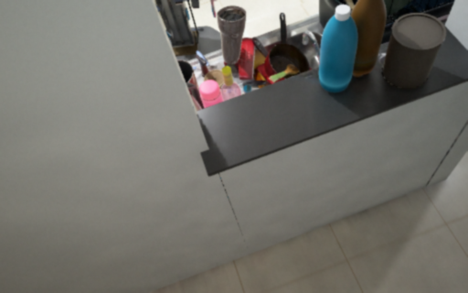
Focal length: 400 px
- width of the dark cylindrical container at pixel column 418, row 30: 5.6 inches
- the blue bottle at pixel column 344, row 56_width: 3.8 inches
- sensor-to-dark cylindrical container at pixel column 418, row 30 distance: 44.6 inches
- distance from the tall grey-brown cup at pixel column 227, row 18 to the blue bottle at pixel column 344, row 56: 25.7 inches
